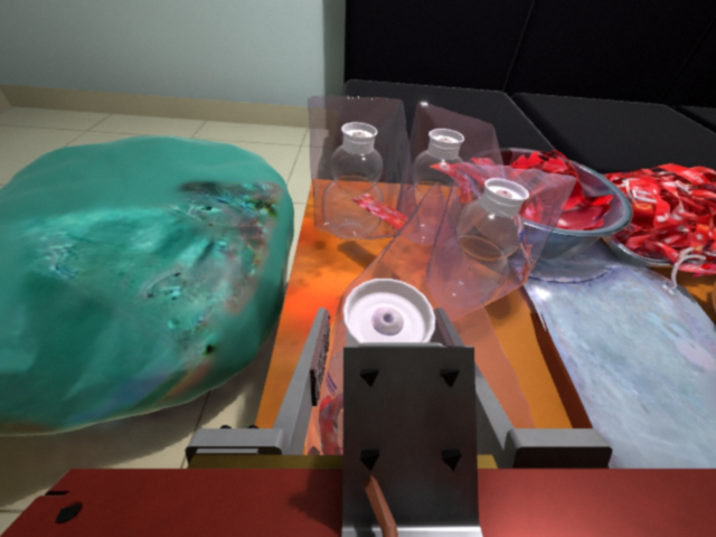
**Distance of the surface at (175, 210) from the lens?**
In this image, the depth of the surface at (175, 210) is roughly 60.4 centimeters.

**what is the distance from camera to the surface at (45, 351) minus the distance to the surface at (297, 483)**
The distance from the camera to the surface at (45, 351) exceeds that to the surface at (297, 483) by 35.9 centimeters.

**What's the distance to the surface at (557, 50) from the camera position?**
The z-distance from the camera to the surface at (557, 50) is 108.9 centimeters.

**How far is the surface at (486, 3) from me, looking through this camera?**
The surface at (486, 3) sits 100.8 centimeters from the camera.

